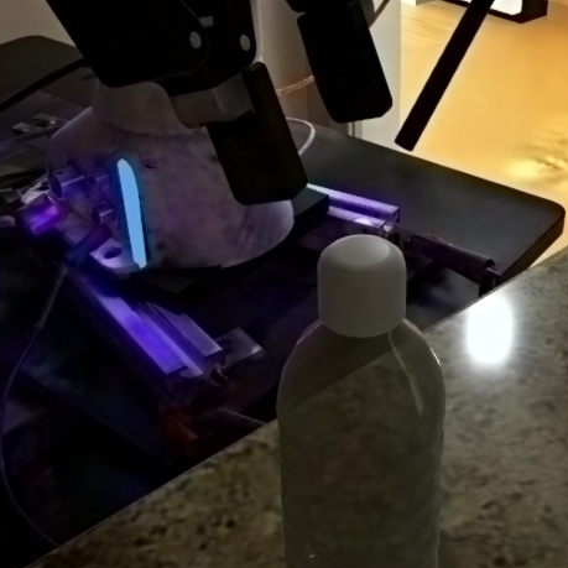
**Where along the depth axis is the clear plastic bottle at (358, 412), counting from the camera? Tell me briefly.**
From the viewpoint of this photo, the clear plastic bottle at (358, 412) is 290 mm away.

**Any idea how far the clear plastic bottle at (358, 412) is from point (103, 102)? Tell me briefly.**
Measured in 3D, the distance from the clear plastic bottle at (358, 412) to point (103, 102) is 412 mm.

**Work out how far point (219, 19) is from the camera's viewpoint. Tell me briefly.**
In camera coordinates, point (219, 19) has a depth of 223 mm.

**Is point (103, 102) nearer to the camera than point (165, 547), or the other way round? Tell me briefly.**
Out of point (165, 547) and point (103, 102), closest to the camera is point (165, 547).

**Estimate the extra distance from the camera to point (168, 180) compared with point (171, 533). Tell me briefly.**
Seen from the camera, point (168, 180) lies further off than point (171, 533) by about 221 mm.

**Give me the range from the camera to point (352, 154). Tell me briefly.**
The distance between the lens and point (352, 154) is 965 mm.

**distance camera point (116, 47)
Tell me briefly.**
Relative to the camera, point (116, 47) sits at a depth of 213 mm.

